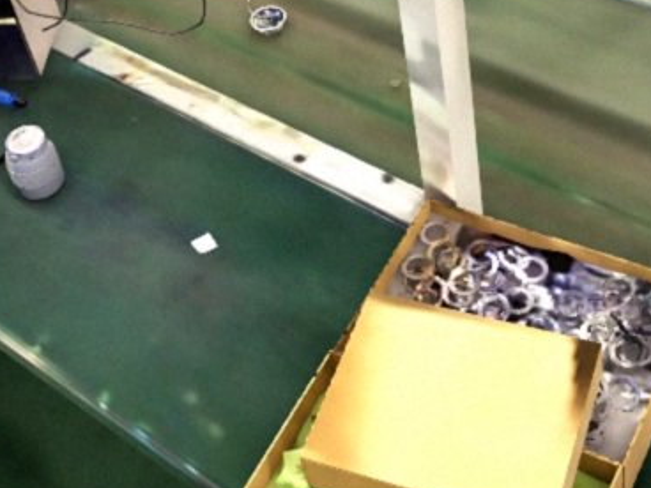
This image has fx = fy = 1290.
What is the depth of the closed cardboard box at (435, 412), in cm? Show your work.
True size ≈ 21.2 cm
Edges: (329, 389), (583, 446)
Size in the image = √((583 − 329)² + (446 − 389)²) = 260 px
Depth = focal length × true size / size in the image = 1290 × 21.2 / 260 = 105.2 cm
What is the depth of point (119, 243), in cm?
143.1
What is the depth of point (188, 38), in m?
1.67
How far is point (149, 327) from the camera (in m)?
1.34
